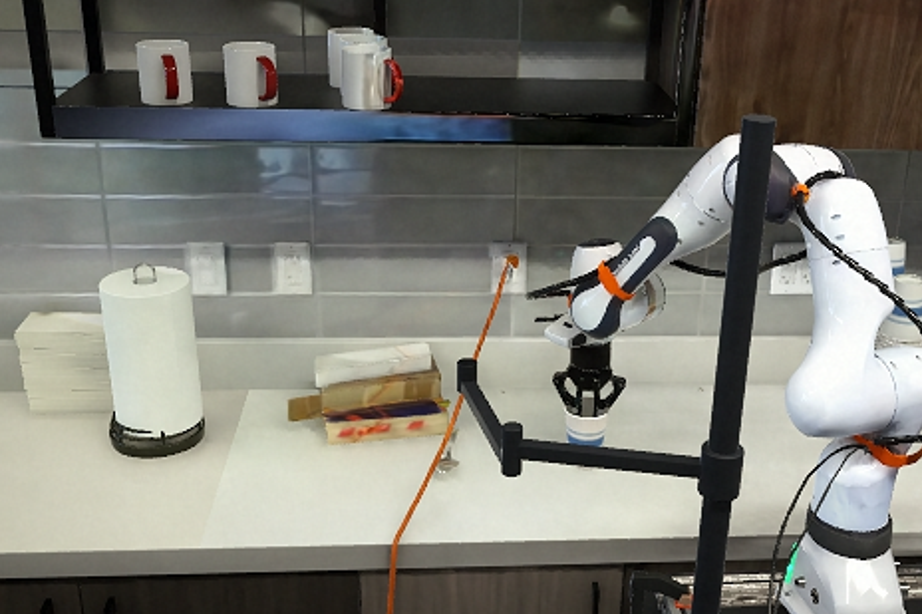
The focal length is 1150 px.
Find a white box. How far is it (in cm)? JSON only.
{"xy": [346, 368], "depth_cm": 223.6}
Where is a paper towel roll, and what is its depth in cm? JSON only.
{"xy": [161, 307], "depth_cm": 202.7}
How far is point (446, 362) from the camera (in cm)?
241.6
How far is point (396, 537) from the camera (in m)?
1.89
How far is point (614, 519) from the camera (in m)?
1.99
